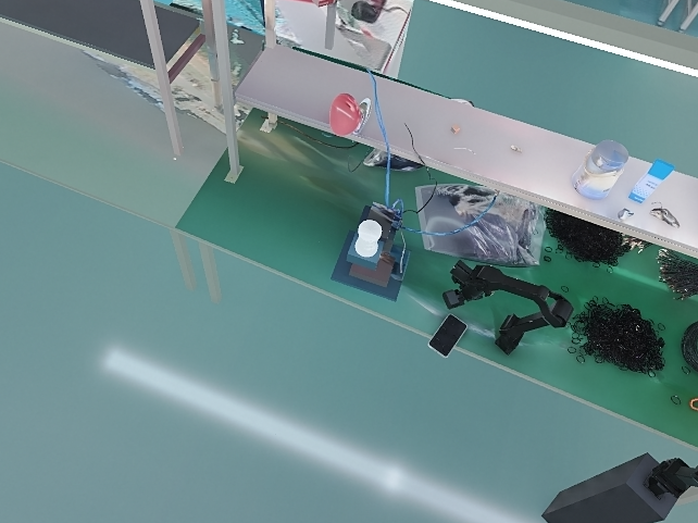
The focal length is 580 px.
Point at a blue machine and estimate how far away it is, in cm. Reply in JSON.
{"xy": [358, 256], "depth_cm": 205.1}
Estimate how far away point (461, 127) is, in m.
2.12
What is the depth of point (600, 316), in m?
2.18
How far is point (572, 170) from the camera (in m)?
2.04
